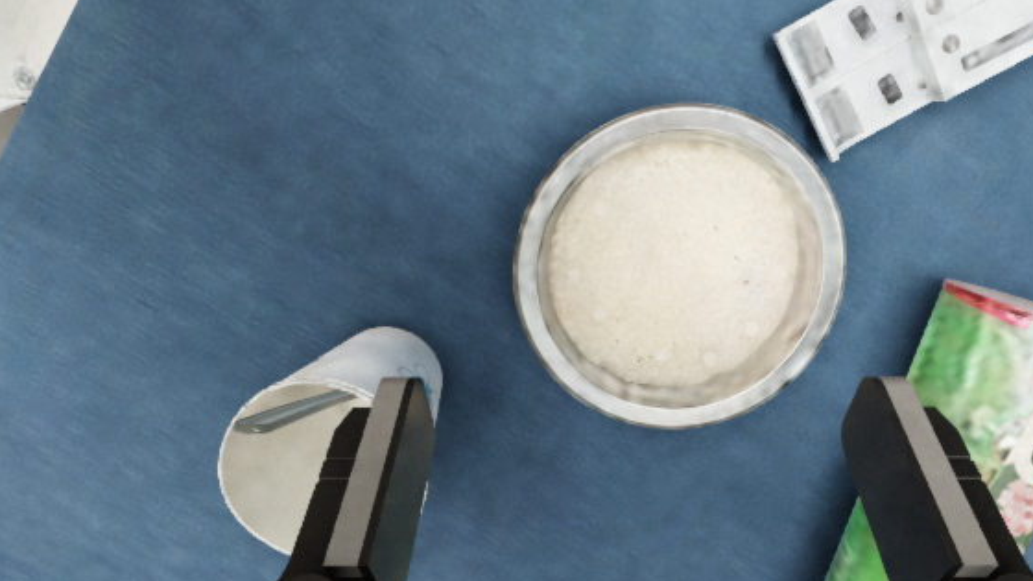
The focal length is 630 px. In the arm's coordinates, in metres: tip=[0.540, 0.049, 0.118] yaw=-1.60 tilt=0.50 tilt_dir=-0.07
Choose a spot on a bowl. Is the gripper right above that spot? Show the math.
Bowl: pixel (679, 154)
Going straight down, the gripper lands at: (605, 250)
Offset right in the picture: about 0.031 m
Offset up in the picture: about 0.041 m
Picture right, in the arm's axes = (cos(yaw), sin(yaw)) = (cos(-1.60), sin(-1.60)) = (-0.029, -1.000)
Picture up, in the arm's axes = (-sin(yaw), cos(yaw)) = (1.000, -0.029)
Move = offset right * picture right + offset up * picture up = 0.031 * (-0.029, -1.000) + 0.041 * (1.000, -0.029) = (0.040, -0.032) m
Goal = tip + move = (0.540, 0.049) + (0.040, -0.032) = (0.580, 0.017) m
Distance to move = sqrt(0.040^2 + (-0.032)^2) = 0.051 m
Lined up (within 0.02 m)? 0.051 >= 0.02, so no
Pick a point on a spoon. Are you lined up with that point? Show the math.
Spoon: pixel (266, 423)
Going straight down, the gripper lands at: (605, 250)
Offset right in the picture: about -0.096 m
Offset up in the picture: about -0.026 m
Picture right, in the arm's axes = (cos(yaw), sin(yaw)) = (cos(-1.60), sin(-1.60)) = (-0.029, -1.000)
Picture up, in the arm's axes = (-sin(yaw), cos(yaw)) = (1.000, -0.029)
Move = offset right * picture right + offset up * picture up = -0.096 * (-0.029, -1.000) + (-0.026) * (1.000, -0.029) = (-0.023, 0.097) m
Goal = tip + move = (0.540, 0.049) + (-0.023, 0.097) = (0.517, 0.146) m
Distance to move = sqrt((-0.023)^2 + 0.097^2) = 0.100 m
Lined up (within 0.02 m)? 0.100 >= 0.02, so no
